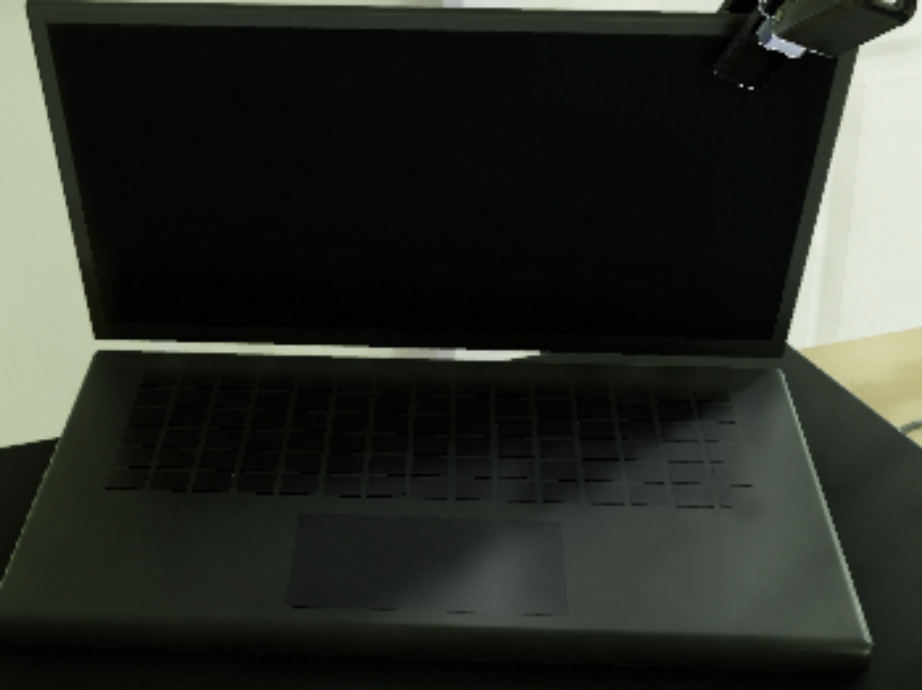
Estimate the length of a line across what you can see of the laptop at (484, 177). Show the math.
Real span ≈ 33.8 cm
Endpoints: (58, 166), (823, 187)
Apparent span = √((823 − 58)² + (187 − 166)²) = 765 px
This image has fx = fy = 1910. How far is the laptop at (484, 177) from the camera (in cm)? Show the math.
Depth = focal length × real span / apparent span = 1910 × 33.8 / 765 = 84.4 cm
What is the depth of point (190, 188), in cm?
85.6
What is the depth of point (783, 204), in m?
0.844
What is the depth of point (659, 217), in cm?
85.5
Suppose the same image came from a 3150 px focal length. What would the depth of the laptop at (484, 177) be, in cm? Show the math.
Depth = focal length × real span / apparent span = 3150 × 33.8 / 765 = 139.2 cm
